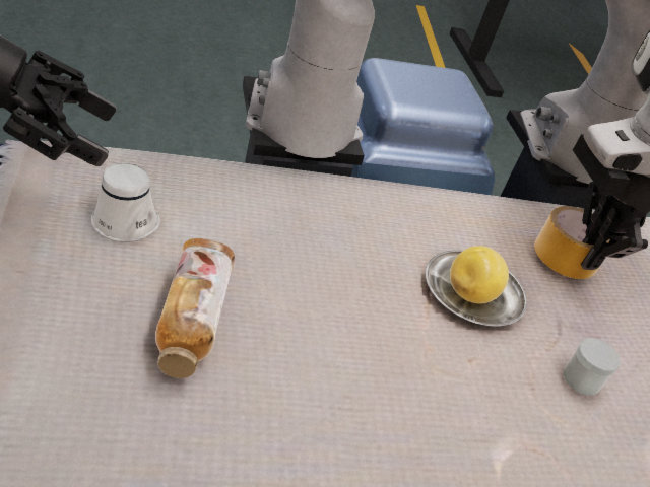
Between pixel (368, 5) and the amber drink bottle at (195, 298), which is nearer the lens? Return JSON.
Answer:
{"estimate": "amber drink bottle at (195, 298)"}
From the camera's point of view, which is nearer: the yellow pear at (467, 277) or pixel (363, 141)? Return JSON.
Answer:
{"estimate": "yellow pear at (467, 277)"}
Depth to the small round container at (577, 383), please. I need it in cm. Return JSON.
Answer:
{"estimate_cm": 86.1}
Ranking pixel (555, 163) and pixel (632, 135) by distance from the camera, which comes out farther? Return JSON.
Answer:
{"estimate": "pixel (555, 163)"}
